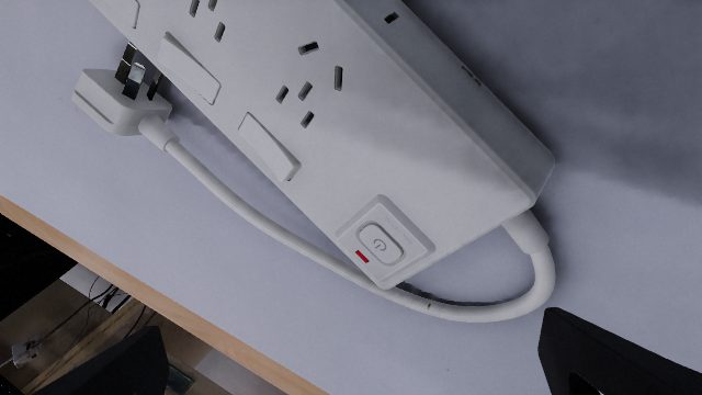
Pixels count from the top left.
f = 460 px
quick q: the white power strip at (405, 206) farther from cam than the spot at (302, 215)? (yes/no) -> No
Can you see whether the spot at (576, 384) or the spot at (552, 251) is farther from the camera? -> The spot at (552, 251)
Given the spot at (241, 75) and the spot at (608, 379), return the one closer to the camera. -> The spot at (608, 379)
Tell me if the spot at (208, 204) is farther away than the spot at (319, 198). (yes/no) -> Yes
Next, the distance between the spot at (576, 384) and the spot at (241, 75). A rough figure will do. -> 14 centimeters
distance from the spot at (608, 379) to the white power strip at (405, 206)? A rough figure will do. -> 9 centimeters
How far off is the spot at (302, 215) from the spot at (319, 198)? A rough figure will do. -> 6 centimeters
